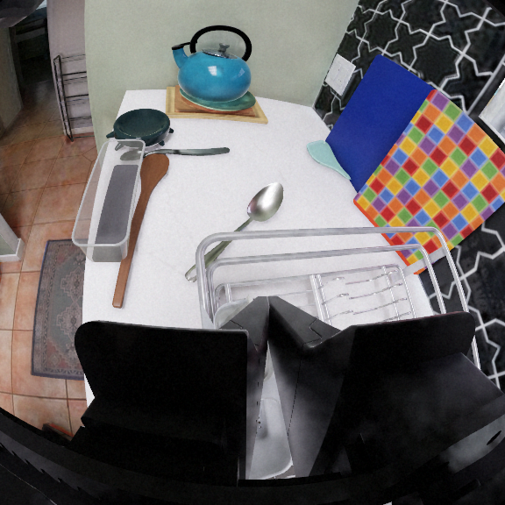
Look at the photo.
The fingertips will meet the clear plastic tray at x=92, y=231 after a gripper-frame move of 247 mm left, 1 mm up and 228 mm forward.
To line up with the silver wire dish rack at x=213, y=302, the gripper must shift left.
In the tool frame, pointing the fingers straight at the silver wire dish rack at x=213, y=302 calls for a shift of 44 mm left and 60 mm down.
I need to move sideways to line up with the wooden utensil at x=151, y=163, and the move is 195 mm left.
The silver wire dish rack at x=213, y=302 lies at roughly 250 mm from the camera.
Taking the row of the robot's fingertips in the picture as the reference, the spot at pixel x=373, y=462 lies below it.
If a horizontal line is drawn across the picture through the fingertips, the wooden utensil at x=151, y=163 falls above it.
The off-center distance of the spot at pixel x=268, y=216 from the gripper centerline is 25 mm right.
